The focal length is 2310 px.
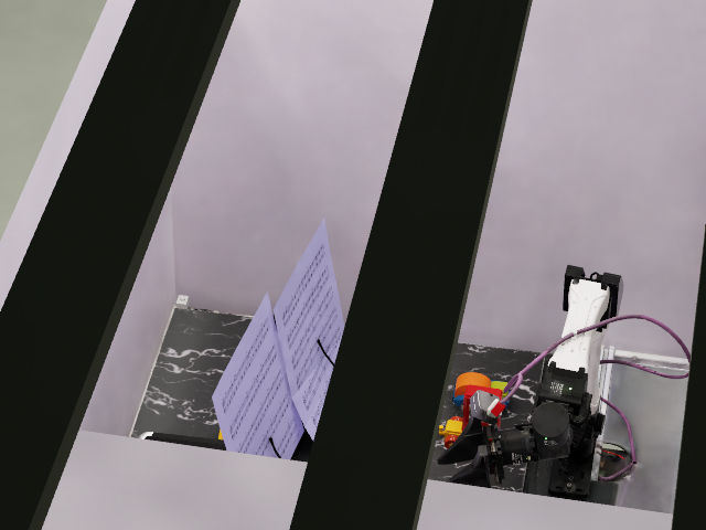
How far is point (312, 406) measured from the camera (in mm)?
3483

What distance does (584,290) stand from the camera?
12.240ft

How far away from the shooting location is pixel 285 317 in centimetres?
335.7

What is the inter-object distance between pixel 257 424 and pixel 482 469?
432mm

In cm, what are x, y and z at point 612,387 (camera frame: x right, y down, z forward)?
(47.4, 22.2, 420.9)

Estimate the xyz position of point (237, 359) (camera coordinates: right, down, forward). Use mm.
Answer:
(-161, 132, 3222)

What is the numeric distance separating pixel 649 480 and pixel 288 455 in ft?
2.839

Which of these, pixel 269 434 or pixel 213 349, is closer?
pixel 269 434

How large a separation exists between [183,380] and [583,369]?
88.9 cm

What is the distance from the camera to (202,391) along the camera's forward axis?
419.8 cm

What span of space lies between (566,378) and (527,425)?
0.391 ft

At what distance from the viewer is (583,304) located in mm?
3714

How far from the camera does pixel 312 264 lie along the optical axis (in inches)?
135.24

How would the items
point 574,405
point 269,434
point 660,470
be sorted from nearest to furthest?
1. point 269,434
2. point 574,405
3. point 660,470

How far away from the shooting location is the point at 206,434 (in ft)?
13.513

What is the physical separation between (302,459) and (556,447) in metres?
0.400

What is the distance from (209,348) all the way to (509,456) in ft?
2.850

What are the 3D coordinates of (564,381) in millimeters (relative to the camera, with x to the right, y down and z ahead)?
(332, 183, 3627)

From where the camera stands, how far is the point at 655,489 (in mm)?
4026

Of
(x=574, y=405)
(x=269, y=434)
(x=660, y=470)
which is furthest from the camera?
(x=660, y=470)

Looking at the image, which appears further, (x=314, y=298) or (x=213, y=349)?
(x=213, y=349)

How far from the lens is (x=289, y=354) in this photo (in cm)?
339.1
